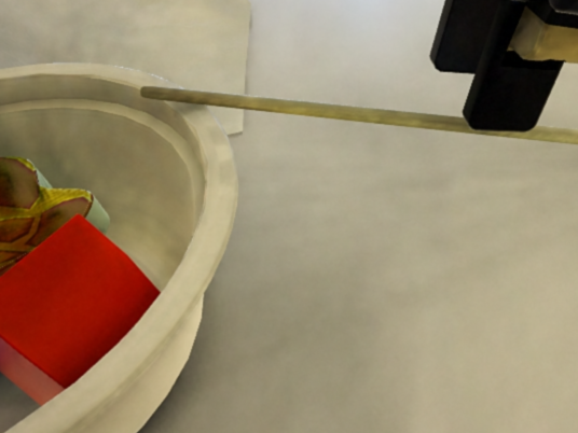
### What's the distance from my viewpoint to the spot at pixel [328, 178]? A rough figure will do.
approximately 0.24 m

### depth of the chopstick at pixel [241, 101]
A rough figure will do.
approximately 0.18 m

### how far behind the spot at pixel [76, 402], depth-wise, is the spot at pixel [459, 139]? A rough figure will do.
approximately 0.13 m

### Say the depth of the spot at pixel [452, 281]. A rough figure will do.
approximately 0.19 m

